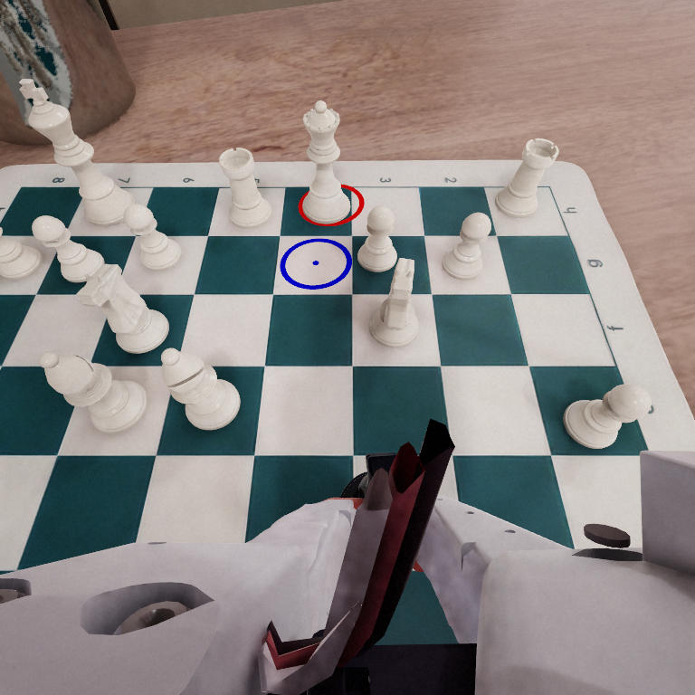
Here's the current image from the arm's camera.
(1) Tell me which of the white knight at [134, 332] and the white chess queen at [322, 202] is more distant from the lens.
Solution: The white chess queen, by depth.
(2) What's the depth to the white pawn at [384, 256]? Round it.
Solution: The white pawn at [384, 256] sits about 19 centimetres away.
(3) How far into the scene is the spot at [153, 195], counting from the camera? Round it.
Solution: Close to 22 centimetres.
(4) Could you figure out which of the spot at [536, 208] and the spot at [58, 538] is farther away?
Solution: My answer is the spot at [536, 208].
